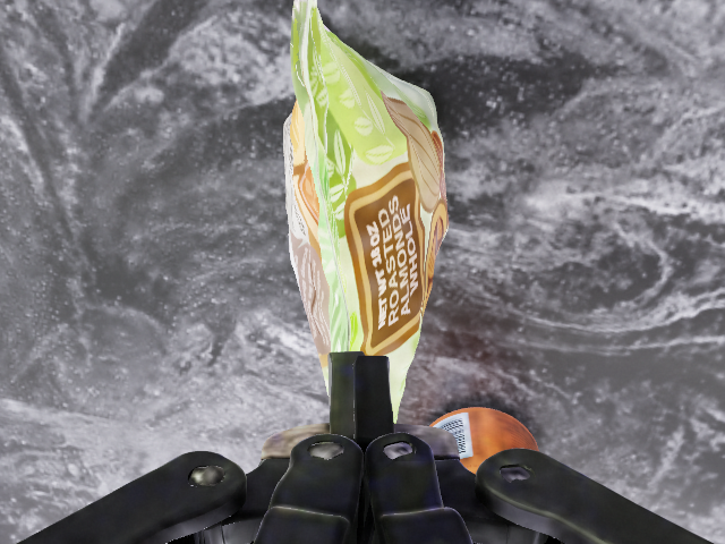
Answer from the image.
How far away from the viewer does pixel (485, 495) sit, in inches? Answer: 4.9 inches.
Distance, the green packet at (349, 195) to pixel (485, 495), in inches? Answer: 5.1 inches.
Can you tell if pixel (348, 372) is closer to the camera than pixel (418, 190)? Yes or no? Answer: Yes.
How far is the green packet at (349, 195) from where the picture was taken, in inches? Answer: 9.4 inches.
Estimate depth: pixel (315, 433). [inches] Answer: 5.9 inches.
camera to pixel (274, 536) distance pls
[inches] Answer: 4.1 inches.
